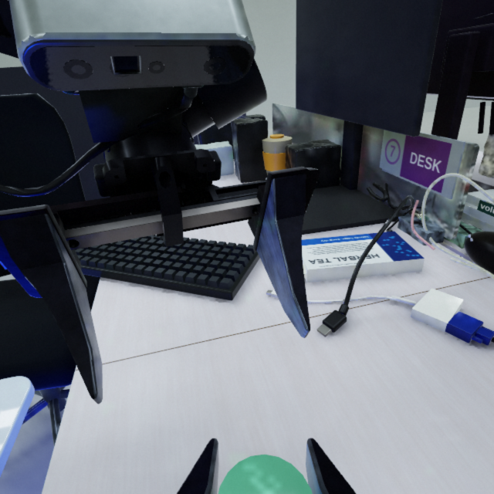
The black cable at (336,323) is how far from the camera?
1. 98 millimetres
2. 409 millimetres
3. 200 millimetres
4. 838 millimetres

2

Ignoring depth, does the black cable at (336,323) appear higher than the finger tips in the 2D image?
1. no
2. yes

2

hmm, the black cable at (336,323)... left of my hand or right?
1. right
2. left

1

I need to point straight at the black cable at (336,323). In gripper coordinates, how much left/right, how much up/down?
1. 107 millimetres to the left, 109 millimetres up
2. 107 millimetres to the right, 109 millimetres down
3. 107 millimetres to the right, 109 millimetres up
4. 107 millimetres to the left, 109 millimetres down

2

